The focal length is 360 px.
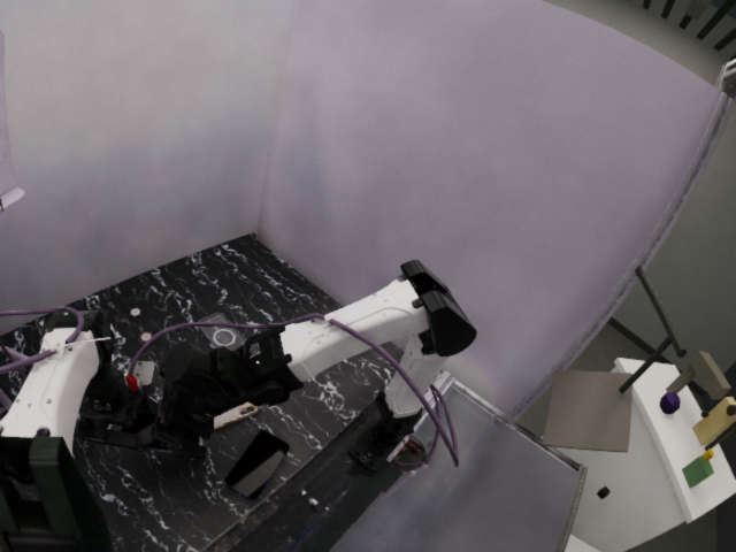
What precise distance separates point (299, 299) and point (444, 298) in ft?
2.144

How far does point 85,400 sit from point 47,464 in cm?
35.2

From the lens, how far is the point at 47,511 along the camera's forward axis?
0.137 m

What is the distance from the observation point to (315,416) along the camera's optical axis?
72.8 cm

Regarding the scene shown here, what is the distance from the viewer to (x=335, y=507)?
0.576 m

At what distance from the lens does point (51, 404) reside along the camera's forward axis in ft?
0.646

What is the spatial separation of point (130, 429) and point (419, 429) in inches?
24.06

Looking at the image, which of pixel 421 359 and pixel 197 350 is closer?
pixel 197 350

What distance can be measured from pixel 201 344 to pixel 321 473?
1.349 feet

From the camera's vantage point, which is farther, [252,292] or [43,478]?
[252,292]

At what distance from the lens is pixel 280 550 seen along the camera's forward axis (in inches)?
18.89

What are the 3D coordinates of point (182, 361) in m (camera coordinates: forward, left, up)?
(0.382, 0.224, -0.104)

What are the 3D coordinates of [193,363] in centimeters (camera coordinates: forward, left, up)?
(37.9, 20.7, -10.4)

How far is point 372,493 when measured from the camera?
0.616 m

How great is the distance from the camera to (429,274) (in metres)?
0.463

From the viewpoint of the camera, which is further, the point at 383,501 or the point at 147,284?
the point at 147,284

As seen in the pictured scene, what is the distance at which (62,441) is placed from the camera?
0.169 metres

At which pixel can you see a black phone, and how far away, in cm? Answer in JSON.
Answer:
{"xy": [257, 476], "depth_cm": 57.1}
